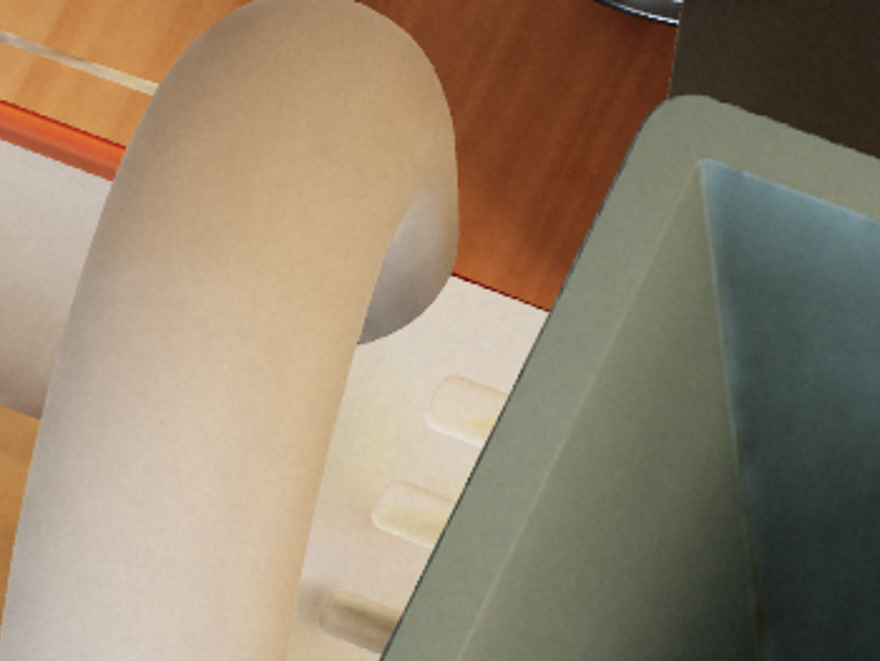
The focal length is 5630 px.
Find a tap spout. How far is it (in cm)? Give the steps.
Pixel: (350, 147)
Edge pixels: (13, 545), (291, 627)
Size in the image = √((291 − 13)² + (627 − 545)²) = 290 px
Real size ≈ 2.6 cm
Depth = focal length × real size / size in the image = 5630 × 2.6 / 290 = 50.5 cm
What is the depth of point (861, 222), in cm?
56.7
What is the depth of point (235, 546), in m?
0.51
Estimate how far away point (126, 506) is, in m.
0.51
